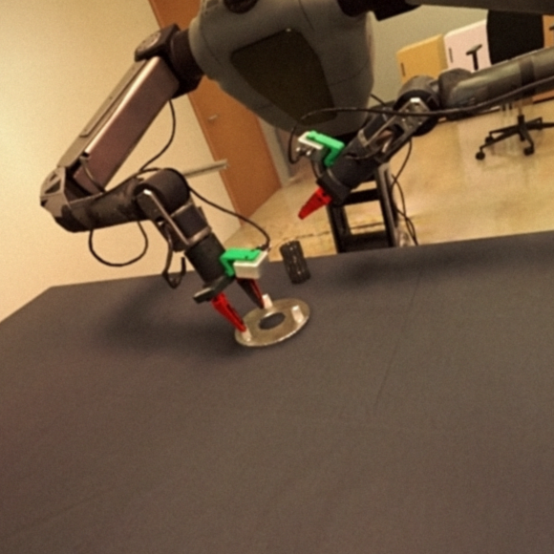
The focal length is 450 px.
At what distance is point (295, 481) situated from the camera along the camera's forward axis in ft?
1.580

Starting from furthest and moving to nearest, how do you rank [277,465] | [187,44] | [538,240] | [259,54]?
[187,44], [259,54], [538,240], [277,465]

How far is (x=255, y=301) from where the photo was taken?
754mm

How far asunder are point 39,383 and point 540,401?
0.870m

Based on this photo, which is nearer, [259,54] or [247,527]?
[247,527]

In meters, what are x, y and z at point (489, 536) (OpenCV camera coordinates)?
(0.176, 0.216, 0.369)

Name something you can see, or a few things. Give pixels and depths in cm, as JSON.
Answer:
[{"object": "silver round plate", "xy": [254, 334], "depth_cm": 76.2}]

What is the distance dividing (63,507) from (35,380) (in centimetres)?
42.0

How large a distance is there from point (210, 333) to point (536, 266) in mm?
547

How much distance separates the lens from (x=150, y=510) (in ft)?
1.690

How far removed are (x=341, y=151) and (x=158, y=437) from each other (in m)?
0.501

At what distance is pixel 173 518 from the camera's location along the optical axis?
494mm

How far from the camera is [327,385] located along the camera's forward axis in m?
0.601

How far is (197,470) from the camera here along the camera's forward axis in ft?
1.789

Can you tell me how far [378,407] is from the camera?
0.535m

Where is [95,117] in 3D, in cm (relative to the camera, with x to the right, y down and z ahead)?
(-34.9, -30.6, 87.5)

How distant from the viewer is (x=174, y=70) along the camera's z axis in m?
0.948
